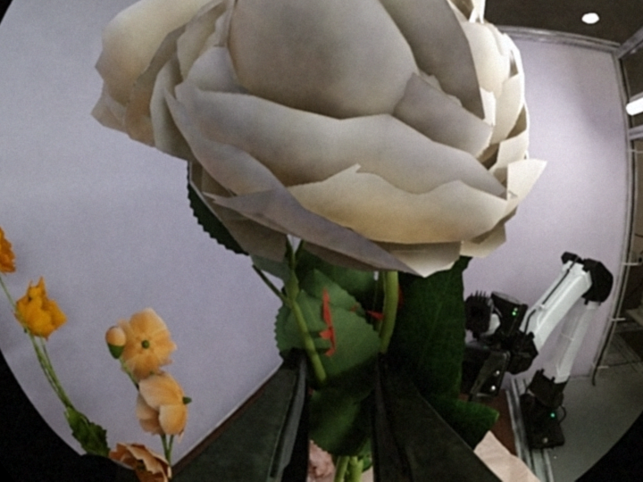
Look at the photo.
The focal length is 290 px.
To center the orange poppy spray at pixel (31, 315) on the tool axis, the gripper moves 11.2 in left and 2.2 in down.
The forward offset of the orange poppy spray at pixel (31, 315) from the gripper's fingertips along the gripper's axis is 0.5 in.
